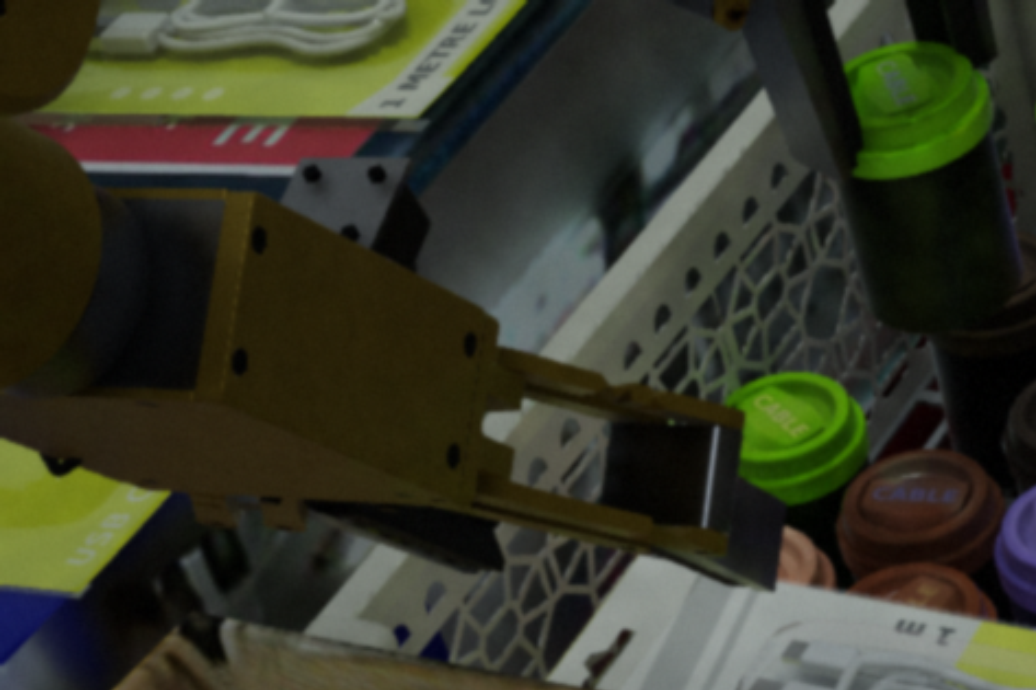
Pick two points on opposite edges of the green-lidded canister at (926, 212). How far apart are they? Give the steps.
Actual size ≈ 8.5 cm
Opposite edges: (894, 43), (949, 330)
Size in the image = sqrt((949 - 894)^2 + (330 - 43)^2) = 292 px
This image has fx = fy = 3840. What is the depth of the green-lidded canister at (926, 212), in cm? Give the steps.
Depth = focal length * actual size / size in the image = 3840 * 8.5 / 292 = 111.8 cm
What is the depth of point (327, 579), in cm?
110.3
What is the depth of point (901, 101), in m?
1.092
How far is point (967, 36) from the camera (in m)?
1.102
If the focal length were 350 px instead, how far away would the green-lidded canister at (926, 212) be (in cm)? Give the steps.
Depth = focal length * actual size / size in the image = 350 * 8.5 / 292 = 10.2 cm
